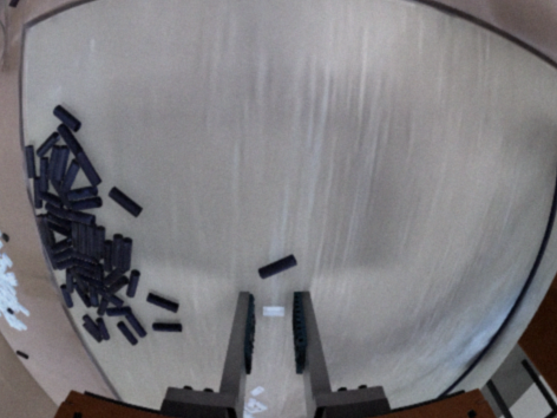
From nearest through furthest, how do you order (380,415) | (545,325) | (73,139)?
(380,415), (73,139), (545,325)

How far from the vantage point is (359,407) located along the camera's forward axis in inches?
2.94

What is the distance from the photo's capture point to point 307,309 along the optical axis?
0.444ft

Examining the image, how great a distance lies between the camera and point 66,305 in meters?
0.156

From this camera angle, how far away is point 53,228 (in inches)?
5.19

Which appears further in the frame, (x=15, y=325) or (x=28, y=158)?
(x=15, y=325)

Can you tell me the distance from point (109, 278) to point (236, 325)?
0.089 metres

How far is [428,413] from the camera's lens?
0.065 m

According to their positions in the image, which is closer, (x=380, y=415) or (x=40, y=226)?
(x=380, y=415)

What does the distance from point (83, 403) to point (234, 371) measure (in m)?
0.063

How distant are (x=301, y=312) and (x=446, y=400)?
3.27 inches

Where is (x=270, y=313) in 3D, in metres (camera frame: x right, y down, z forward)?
(-0.004, 0.063, 0.157)

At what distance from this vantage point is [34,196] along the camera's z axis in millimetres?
124

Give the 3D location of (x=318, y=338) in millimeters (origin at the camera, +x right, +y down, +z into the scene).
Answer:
(19, 60, 117)

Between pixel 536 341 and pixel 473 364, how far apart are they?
0.304m

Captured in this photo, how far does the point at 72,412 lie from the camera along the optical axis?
0.057m

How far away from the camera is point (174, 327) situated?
160 mm
